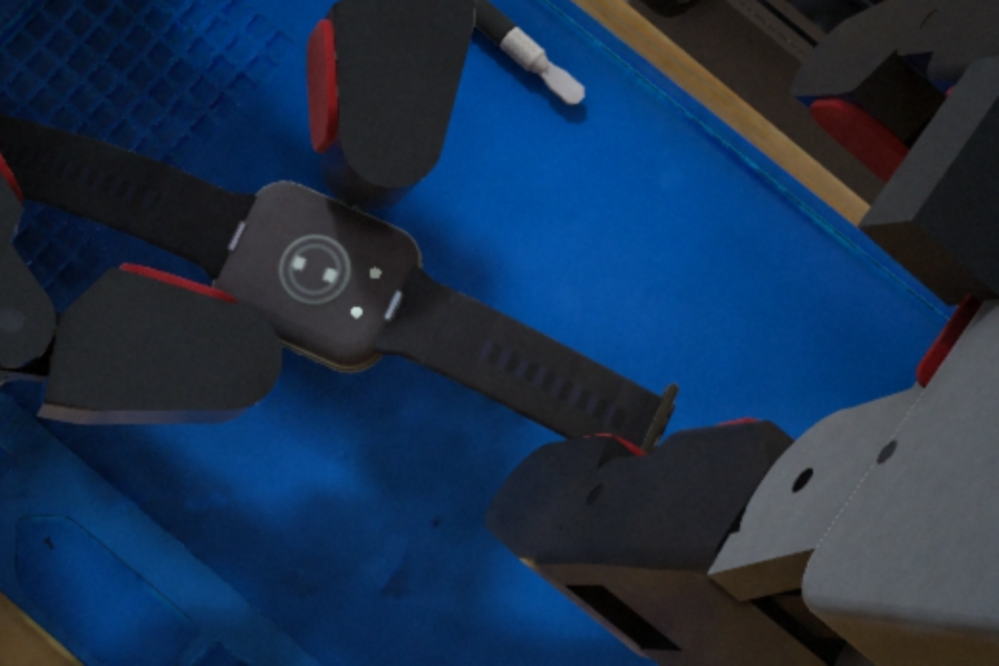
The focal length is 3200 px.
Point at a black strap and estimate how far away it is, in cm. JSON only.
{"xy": [137, 183], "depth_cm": 80.5}
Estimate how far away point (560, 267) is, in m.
0.87
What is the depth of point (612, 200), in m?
0.88
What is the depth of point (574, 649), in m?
0.84
